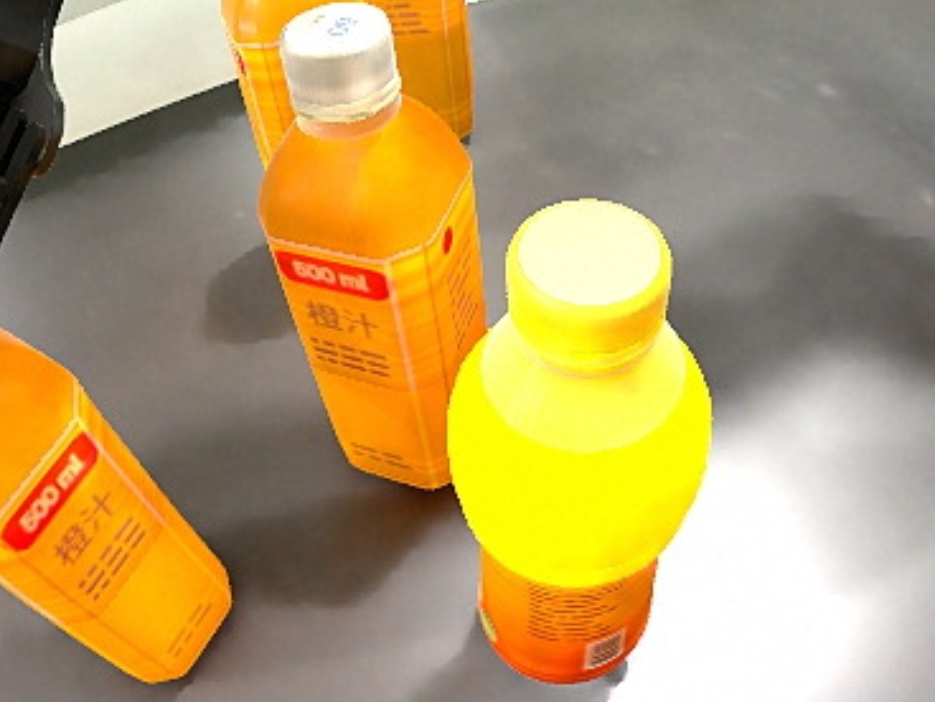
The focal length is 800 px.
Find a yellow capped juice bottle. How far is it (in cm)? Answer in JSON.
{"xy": [534, 456], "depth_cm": 16.1}
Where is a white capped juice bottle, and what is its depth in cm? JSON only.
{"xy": [390, 286], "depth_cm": 24.3}
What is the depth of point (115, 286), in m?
0.449
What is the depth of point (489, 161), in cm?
50.1
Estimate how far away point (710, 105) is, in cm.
52.7
